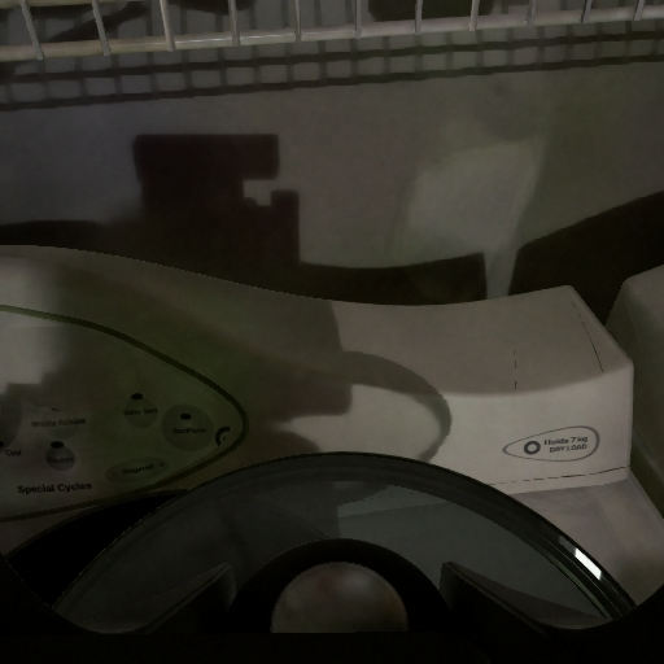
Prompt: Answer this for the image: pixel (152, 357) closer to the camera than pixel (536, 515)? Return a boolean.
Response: False

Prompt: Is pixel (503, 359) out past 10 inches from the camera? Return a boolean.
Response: True

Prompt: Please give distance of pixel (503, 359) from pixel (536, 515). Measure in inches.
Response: 9 inches.

